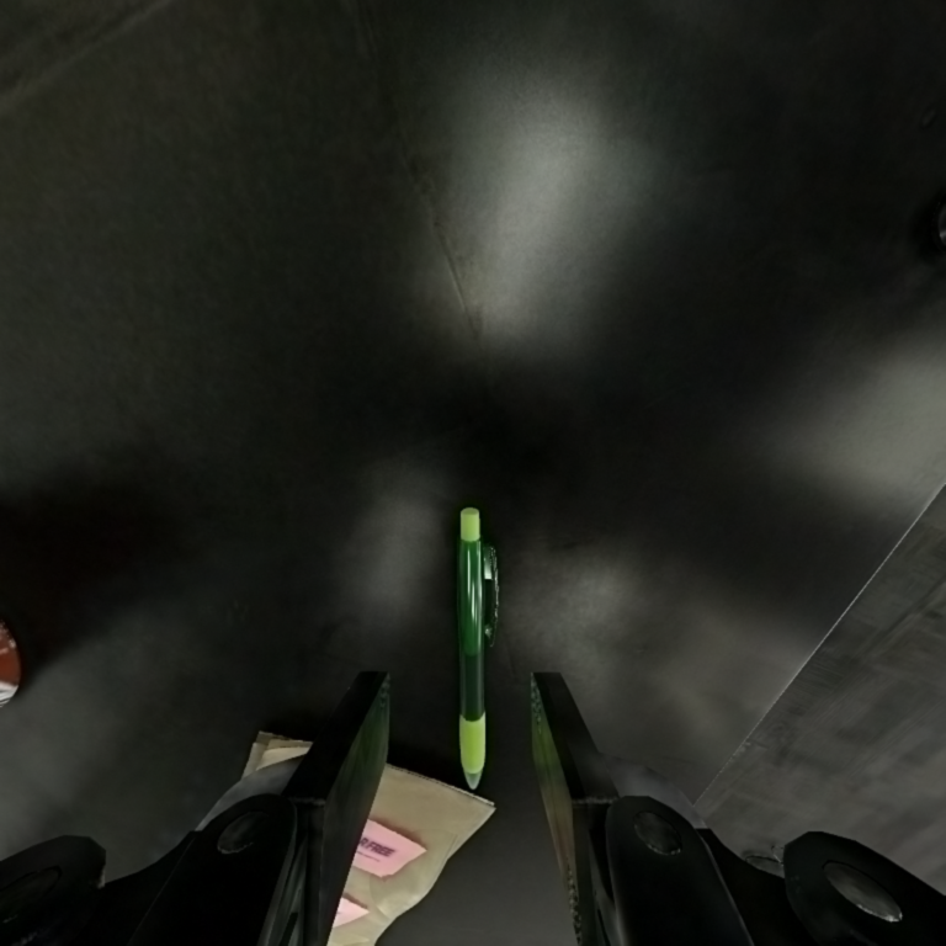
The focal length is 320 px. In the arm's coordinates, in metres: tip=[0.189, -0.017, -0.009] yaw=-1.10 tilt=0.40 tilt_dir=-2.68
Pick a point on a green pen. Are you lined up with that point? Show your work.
Green pen: at (473, 585)
Spot straight below the gripper: (464, 621)
Gap right in the picture: about 0.004 m
Gap up in the picture: about 0.016 m
Picture right, in the arm's axes = (cos(yaw), sin(yaw)) = (cos(-1.10), sin(-1.10)) = (0.454, -0.891)
Picture up, in the arm's axes = (-sin(yaw), cos(yaw)) = (0.891, 0.454)
Move = gap right * picture right + gap up * picture up = 0.004 * (0.454, -0.891) + 0.016 * (0.891, 0.454) = (0.016, 0.004) m
Goal = tip + move = (0.189, -0.017) + (0.016, 0.004) = (0.205, -0.013) m
Length of the move = sqrt(0.016^2 + 0.004^2) = 0.016 m
Lined up (within 0.02 m)? 0.016 < 0.02, so yes
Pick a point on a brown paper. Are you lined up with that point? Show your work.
Brown paper: at (446, 803)
Spot straight below the gripper: (464, 621)
Gap right in the picture: about -0.009 m
Gap up in the picture: about -0.108 m
Picture right, in the arm's axes = (cos(yaw), sin(yaw)) = (cos(-1.10), sin(-1.10)) = (0.454, -0.891)
Picture up, in the arm's axes = (-sin(yaw), cos(yaw)) = (0.891, 0.454)
Move = gap right * picture right + gap up * picture up = -0.009 * (0.454, -0.891) + (-0.108) * (0.891, 0.454) = (-0.100, -0.041) m
Goal = tip + move = (0.189, -0.017) + (-0.100, -0.041) = (0.089, -0.058) m
Length of the move = sqrt((-0.100)^2 + (-0.041)^2) = 0.108 m
Lined up (within 0.02 m)? 0.108 >= 0.02, so no
